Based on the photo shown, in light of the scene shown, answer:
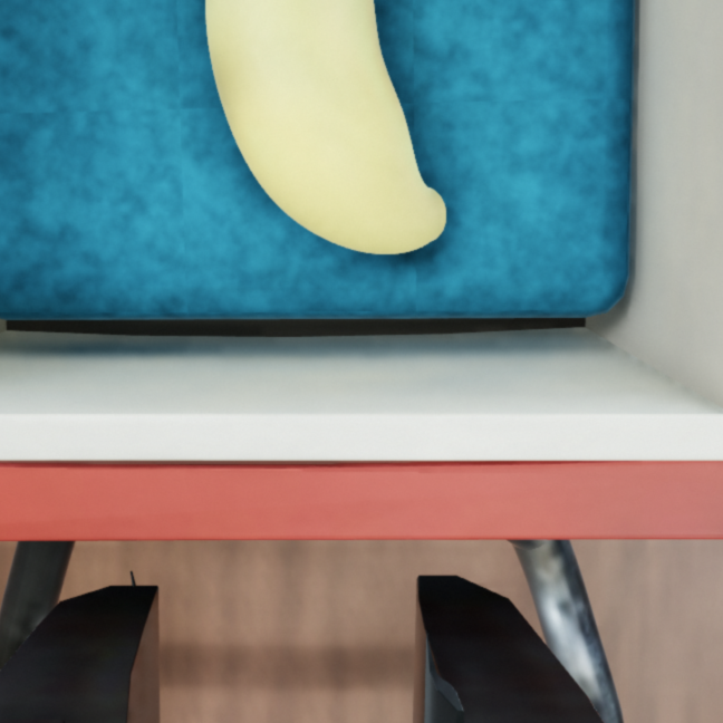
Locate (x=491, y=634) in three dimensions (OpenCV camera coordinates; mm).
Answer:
(15, 32, 142)

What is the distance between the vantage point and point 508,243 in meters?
0.171

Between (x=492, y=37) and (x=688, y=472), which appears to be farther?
(x=492, y=37)

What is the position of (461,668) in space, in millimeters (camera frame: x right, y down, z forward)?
(11, 34, 134)

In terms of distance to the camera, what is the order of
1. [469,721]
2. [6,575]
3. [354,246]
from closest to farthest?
1. [469,721]
2. [354,246]
3. [6,575]

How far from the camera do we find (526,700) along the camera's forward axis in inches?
5.05

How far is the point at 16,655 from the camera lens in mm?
136

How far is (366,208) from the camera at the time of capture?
0.153 m

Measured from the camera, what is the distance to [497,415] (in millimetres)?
133

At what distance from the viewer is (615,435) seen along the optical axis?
13.3cm

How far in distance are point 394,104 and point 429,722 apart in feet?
0.253

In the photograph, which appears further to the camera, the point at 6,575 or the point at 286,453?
the point at 6,575

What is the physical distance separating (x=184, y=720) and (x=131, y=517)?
10.7 centimetres

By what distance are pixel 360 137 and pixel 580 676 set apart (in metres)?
0.091

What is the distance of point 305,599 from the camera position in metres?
0.224

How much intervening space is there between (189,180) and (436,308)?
41 millimetres

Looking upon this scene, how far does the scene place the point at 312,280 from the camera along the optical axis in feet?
0.562
